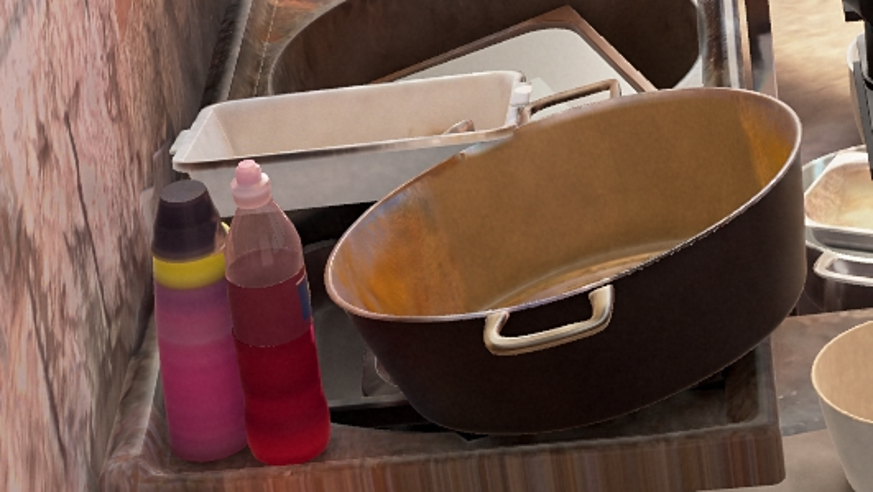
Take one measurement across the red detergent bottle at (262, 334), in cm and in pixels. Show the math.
Physical size ~ 6.3 cm
Edge pixels: (233, 339), (313, 326)
Size in pixels = sqrt((313 - 233)**2 + (339 - 326)**2) = 81 px
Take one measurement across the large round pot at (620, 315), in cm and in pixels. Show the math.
Physical size ~ 39.1 cm
Edge pixels: (394, 382), (802, 124)
Size in pixels = sqrt((802 - 394)**2 + (382 - 124)**2) = 483 px
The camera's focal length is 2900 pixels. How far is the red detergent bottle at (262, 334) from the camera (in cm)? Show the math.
Depth = focal length * physical size / size in pixels = 2900 * 6.3 / 81 = 225.6 cm
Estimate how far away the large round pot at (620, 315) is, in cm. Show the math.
Depth = focal length * physical size / size in pixels = 2900 * 39.1 / 483 = 234.8 cm
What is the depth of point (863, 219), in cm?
458.4
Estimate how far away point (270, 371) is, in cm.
224.4
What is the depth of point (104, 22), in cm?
244.8
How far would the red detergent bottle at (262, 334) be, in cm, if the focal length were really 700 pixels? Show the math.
Depth = focal length * physical size / size in pixels = 700 * 6.3 / 81 = 54.4 cm
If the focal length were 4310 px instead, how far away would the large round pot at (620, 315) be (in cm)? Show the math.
Depth = focal length * physical size / size in pixels = 4310 * 39.1 / 483 = 348.9 cm
